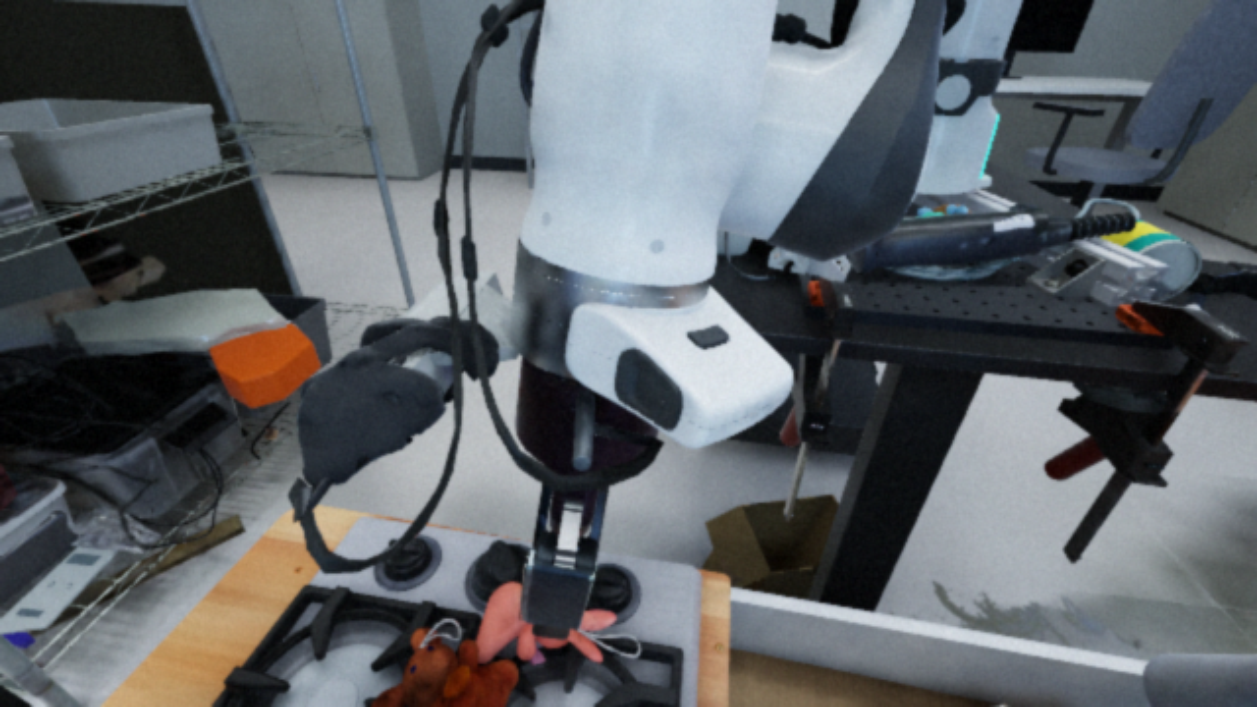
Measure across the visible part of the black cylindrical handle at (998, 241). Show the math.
Actual span ≈ 27.0 cm
Edge pixels: (850, 260), (1134, 224)
Span in the image = √((1134 − 850)² + (260 − 224)²) = 286 px
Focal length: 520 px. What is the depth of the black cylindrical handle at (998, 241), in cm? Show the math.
Distance = focal length × actual span / span in the image = 520 × 27.0 / 286 = 49.1 cm
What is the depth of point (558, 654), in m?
0.338
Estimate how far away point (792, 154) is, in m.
0.236
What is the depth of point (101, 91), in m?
1.228
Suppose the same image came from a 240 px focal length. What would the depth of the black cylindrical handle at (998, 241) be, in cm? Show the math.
Distance = focal length × actual span / span in the image = 240 × 27.0 / 286 = 22.7 cm
